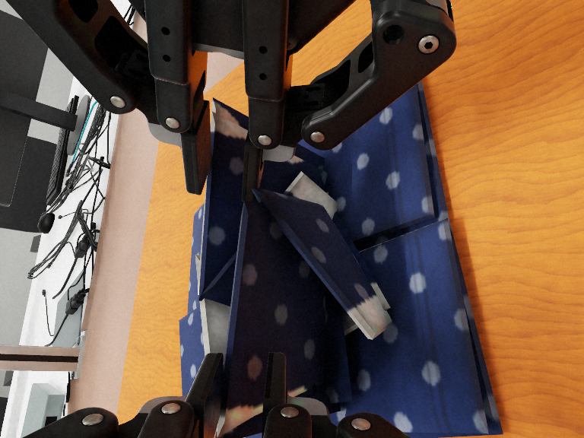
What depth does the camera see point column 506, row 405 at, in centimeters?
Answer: 15.7 cm
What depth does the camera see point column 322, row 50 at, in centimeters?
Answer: 29.6 cm
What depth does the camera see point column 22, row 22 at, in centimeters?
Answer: 137.1 cm
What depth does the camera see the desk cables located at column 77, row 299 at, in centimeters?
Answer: 89.3 cm
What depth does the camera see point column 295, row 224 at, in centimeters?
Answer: 18.8 cm
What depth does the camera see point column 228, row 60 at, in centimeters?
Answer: 59.1 cm
